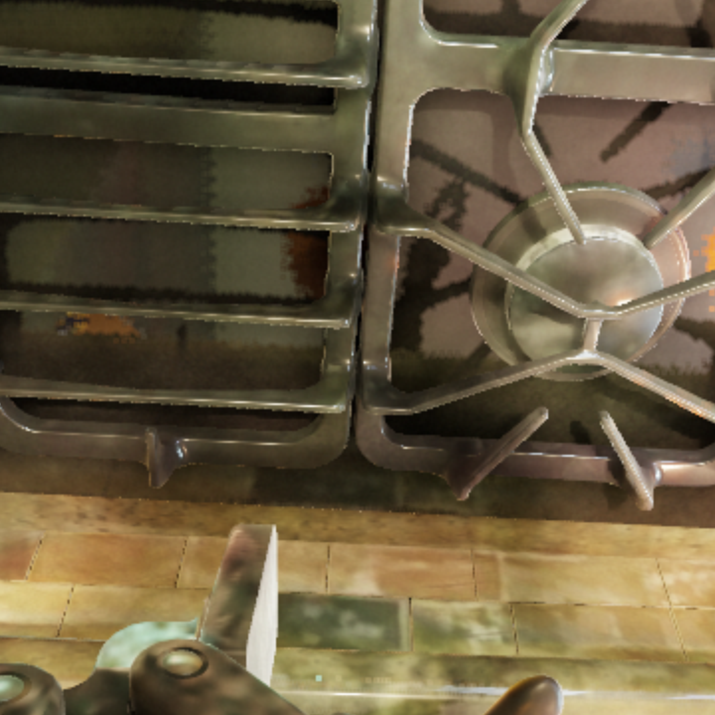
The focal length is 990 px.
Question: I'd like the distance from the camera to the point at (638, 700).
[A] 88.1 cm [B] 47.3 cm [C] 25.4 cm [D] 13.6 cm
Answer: [B]

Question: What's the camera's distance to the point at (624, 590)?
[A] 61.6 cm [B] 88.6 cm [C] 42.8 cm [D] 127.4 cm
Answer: [A]

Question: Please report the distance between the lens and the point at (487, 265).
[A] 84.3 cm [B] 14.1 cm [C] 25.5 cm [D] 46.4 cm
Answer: [D]

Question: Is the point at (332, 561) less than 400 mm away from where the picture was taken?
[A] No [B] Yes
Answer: [A]

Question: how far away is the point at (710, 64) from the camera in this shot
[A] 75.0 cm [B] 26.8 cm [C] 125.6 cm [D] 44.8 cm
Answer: [D]

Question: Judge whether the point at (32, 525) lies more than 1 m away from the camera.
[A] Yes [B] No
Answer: [B]

